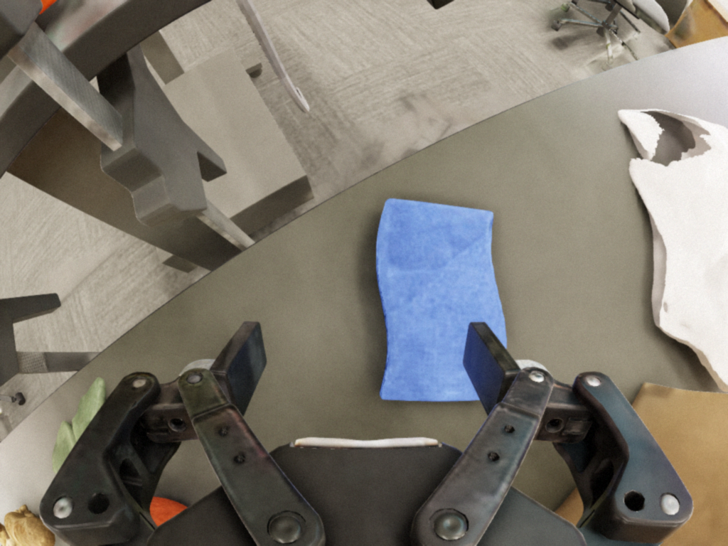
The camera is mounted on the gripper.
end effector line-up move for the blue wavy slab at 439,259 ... Right by 1.6 inches and up by 0.8 inches
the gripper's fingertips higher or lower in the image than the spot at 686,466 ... Higher
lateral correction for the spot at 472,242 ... Right by 2.4 inches
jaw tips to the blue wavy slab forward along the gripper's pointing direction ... 1.5 inches
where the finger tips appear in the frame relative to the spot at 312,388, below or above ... Above
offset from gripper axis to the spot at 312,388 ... Left by 1.2 inches and down by 2.1 inches
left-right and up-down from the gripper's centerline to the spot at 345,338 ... Left by 0.4 inches and down by 1.0 inches
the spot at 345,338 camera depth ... 7.1 inches
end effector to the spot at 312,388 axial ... 0.8 inches
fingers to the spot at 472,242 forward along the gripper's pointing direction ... 1.7 inches
